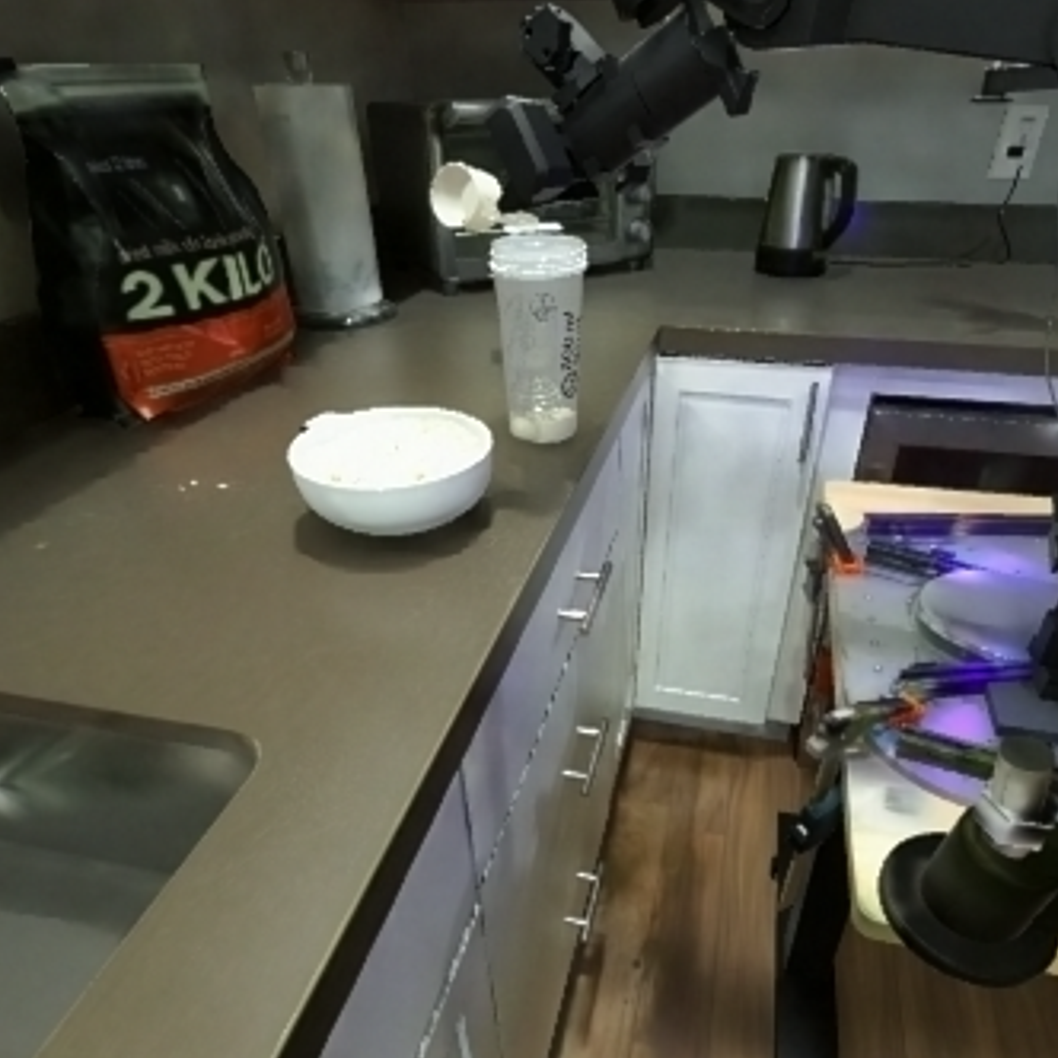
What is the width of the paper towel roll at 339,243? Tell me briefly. Approximately 5.0 inches.
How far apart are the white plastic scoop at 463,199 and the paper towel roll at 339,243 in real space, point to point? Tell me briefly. Somewhere around 20.2 inches.
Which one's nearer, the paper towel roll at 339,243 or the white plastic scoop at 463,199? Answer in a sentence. The white plastic scoop is closer to the camera.
